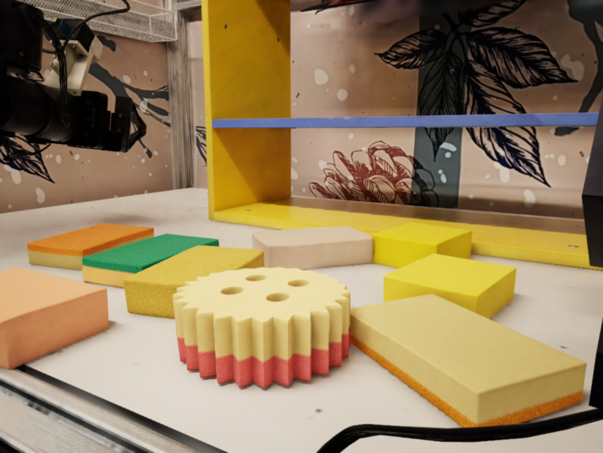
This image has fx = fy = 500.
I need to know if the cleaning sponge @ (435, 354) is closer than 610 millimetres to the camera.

Yes.

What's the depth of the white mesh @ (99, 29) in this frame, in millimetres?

930

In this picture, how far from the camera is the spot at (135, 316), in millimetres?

359

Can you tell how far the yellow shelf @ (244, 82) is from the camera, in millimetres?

746

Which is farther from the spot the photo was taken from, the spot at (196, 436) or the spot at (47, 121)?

spot at (47, 121)

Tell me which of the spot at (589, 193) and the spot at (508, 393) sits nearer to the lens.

spot at (589, 193)

